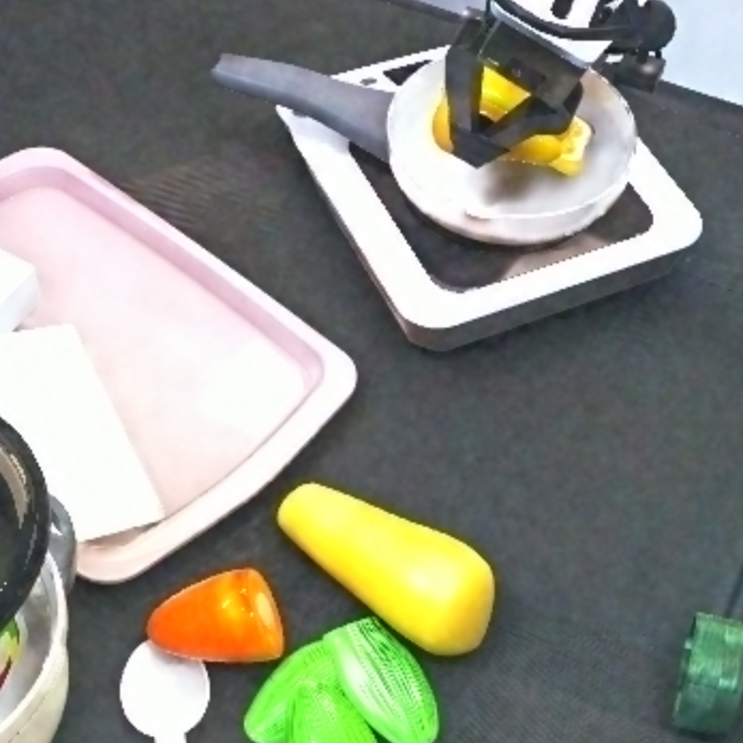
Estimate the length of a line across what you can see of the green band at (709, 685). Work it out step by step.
Actual size ≈ 4.2 cm
Opposite edges: (699, 731), (724, 619)
Size in pixels = √((724 - 699)² + (731 - 619)²) = 115 px
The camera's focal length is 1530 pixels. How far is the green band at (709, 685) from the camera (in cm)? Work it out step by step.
Depth = focal length × actual size / size in pixels = 1530 × 4.2 / 115 = 55.9 cm
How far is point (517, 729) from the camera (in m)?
0.568
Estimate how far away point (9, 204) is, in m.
0.714
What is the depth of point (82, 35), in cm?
80.0
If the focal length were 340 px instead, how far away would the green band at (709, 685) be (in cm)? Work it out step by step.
Depth = focal length × actual size / size in pixels = 340 × 4.2 / 115 = 12.4 cm
